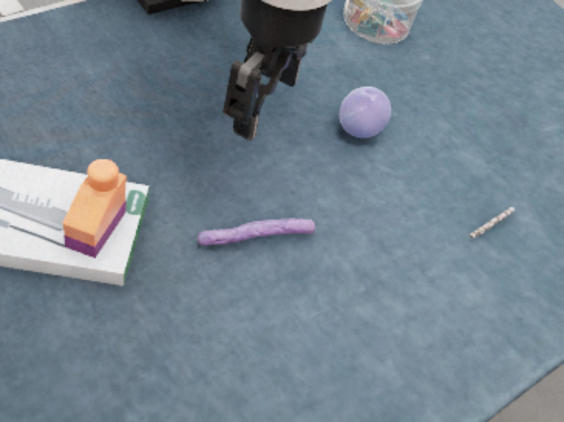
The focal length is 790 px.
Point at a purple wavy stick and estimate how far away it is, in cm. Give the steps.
Location: (272, 228)
Edge pixels: (198, 238), (314, 223)
Size in pixels = sqrt((314 - 198)^2 + (238 - 223)^2) = 117 px
Physical size ≈ 12.6 cm
Depth = focal length * physical size / size in pixels = 790 * 12.6 / 117 = 85.1 cm
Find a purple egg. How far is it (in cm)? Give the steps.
Location: (360, 113)
Edge pixels: (365, 86), (365, 137)
Size in pixels = 137 - 86 = 51 px
Physical size ≈ 6.1 cm
Depth = focal length * physical size / size in pixels = 790 * 6.1 / 51 = 94.5 cm
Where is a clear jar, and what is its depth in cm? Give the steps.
Location: (376, 25)
Edge pixels: (344, 18), (410, 27)
Size in pixels = sqrt((410 - 344)^2 + (27 - 18)^2) = 67 px
Physical size ≈ 9.3 cm
Depth = focal length * physical size / size in pixels = 790 * 9.3 / 67 = 109.7 cm
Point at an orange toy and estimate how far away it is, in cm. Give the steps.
Location: (107, 184)
Edge pixels: (79, 240), (115, 165)
Size in pixels = sqrt((115 - 79)^2 + (240 - 165)^2) = 83 px
Physical size ≈ 7.9 cm
Depth = focal length * physical size / size in pixels = 790 * 7.9 / 83 = 75.2 cm
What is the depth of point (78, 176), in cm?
80.5
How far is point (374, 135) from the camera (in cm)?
96.0
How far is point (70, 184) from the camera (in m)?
0.798
